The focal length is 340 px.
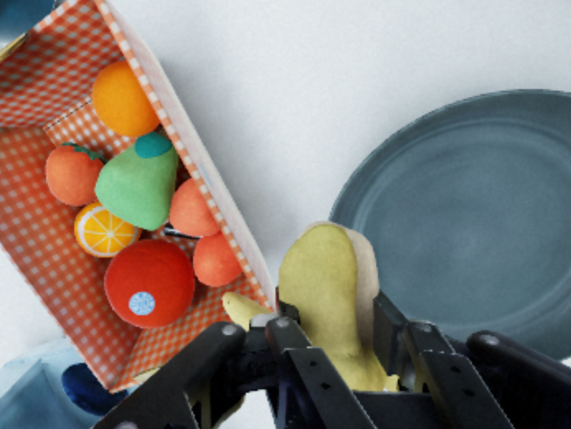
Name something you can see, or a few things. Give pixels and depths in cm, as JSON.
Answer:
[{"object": "red toy fruit", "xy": [83, 172], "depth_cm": 26.7}, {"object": "red plush apple", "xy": [165, 276], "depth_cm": 28.1}, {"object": "green toy fruit", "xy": [144, 169], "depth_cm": 26.3}]

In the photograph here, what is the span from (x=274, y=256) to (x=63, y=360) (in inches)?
10.74

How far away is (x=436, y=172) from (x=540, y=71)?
9.6 centimetres

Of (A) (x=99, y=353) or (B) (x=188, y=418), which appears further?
(A) (x=99, y=353)

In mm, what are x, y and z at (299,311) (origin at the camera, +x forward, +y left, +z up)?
(137, -3, -39)

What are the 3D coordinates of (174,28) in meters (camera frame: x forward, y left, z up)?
(0.279, 0.097, 0.153)

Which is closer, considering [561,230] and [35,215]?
[35,215]

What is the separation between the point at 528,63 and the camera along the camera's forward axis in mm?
283

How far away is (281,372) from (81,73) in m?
0.27

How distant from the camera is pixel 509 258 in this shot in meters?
0.33

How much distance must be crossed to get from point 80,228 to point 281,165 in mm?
189

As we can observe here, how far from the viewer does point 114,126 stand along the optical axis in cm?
25.8

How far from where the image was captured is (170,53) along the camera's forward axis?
0.935 feet

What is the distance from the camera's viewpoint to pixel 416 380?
0.10 metres

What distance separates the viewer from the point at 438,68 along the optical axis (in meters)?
0.28

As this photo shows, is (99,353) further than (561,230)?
No

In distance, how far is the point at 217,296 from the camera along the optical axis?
0.32 meters

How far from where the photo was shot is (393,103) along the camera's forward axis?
0.965ft
